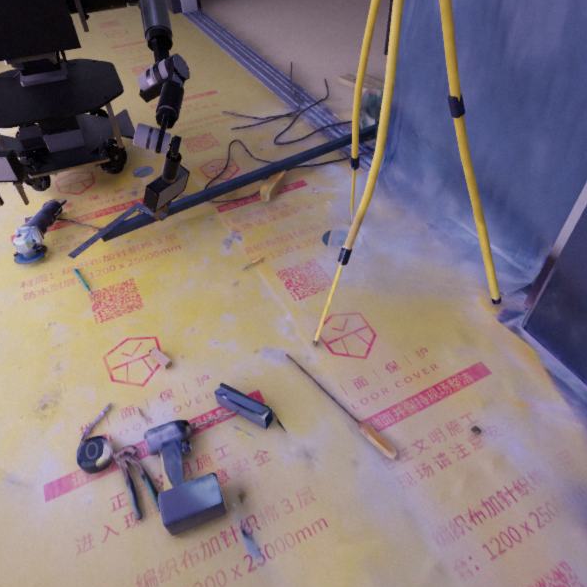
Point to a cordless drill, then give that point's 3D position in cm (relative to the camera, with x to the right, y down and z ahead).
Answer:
(167, 440), at (-27.9, 32.5, 100.2)

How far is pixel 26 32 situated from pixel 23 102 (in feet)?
0.829

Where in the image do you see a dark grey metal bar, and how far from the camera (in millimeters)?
(330, 147), 1817 millimeters

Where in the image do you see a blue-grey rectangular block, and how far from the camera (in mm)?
(233, 402), 1063 mm

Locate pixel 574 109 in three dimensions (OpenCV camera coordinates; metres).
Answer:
(0.630, -0.413, 1.039)

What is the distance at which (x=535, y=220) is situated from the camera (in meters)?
1.208

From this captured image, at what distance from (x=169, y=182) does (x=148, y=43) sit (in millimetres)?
475

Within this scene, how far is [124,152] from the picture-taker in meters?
1.827

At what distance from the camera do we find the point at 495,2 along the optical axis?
43.86 inches

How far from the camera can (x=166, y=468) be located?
0.967 metres

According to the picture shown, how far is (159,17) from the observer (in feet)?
4.571

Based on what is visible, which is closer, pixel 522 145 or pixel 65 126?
pixel 522 145

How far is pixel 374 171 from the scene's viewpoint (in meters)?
0.945

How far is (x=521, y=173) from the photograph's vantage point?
1.210m

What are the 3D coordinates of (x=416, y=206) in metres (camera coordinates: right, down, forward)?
(0.416, -0.295, 1.554)

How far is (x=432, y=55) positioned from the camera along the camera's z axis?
135.6 cm

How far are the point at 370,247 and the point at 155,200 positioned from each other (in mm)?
693

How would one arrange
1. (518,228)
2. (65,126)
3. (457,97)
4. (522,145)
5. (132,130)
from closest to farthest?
1. (457,97)
2. (522,145)
3. (518,228)
4. (65,126)
5. (132,130)

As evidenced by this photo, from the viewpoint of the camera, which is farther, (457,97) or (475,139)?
(475,139)

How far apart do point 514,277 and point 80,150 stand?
1.582 m
